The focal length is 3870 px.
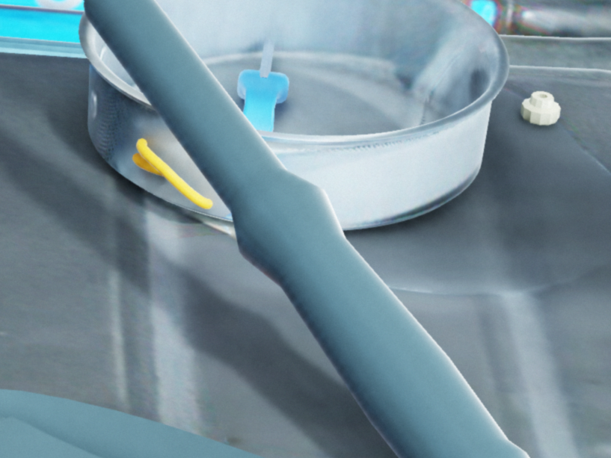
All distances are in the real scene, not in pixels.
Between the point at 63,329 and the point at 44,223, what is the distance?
0.249ft

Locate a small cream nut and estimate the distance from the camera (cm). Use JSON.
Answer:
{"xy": [540, 105], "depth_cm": 146.2}

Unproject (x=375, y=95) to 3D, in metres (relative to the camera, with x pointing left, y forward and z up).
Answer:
(-0.027, 1.467, 0.051)

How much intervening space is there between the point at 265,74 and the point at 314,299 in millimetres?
243

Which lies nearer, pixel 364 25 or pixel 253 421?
pixel 253 421

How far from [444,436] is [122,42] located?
0.626 feet

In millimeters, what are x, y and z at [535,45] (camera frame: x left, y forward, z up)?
(-99, 1674, 79)

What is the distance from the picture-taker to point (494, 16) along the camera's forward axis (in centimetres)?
170.4

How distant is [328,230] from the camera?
1230 mm

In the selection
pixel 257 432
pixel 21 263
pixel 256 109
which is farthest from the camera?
pixel 256 109

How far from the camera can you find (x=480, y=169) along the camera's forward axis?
1428 mm

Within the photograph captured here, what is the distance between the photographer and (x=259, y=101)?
4.670ft

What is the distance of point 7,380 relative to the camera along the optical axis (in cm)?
125.2

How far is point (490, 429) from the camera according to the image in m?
1.184

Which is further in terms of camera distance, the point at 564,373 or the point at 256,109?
the point at 256,109

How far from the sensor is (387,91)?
1.472 metres

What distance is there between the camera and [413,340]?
120.1cm

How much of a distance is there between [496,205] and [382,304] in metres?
0.202
